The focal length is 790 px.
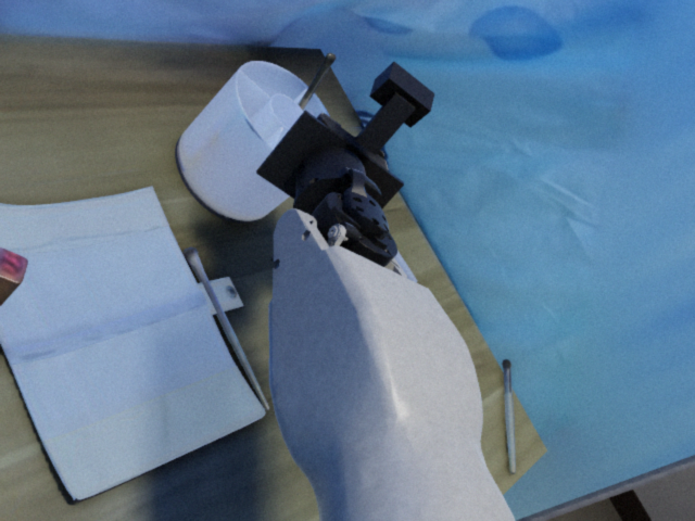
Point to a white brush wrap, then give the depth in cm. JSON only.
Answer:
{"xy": [171, 389], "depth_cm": 63.1}

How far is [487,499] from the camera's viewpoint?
380mm

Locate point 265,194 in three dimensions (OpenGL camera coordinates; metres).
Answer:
(-0.077, 0.062, -0.748)

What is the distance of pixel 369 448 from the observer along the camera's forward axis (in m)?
0.396

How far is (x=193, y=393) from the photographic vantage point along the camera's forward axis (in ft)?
2.109

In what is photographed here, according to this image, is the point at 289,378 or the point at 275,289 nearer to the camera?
the point at 289,378

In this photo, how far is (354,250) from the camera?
508 mm

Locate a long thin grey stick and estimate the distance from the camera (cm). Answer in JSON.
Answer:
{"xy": [230, 333], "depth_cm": 69.8}

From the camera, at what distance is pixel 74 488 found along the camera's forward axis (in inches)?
20.90

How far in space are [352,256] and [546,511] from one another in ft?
2.267

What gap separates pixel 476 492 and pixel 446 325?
0.419ft

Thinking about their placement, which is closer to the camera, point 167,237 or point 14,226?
point 14,226

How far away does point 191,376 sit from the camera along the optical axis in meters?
0.652

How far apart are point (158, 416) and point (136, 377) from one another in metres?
0.035

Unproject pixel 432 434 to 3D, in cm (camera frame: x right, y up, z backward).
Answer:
(4.3, -8.8, -40.0)

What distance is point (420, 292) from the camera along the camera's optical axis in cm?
50.3

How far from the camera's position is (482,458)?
422 millimetres

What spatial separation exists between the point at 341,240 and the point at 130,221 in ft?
0.868
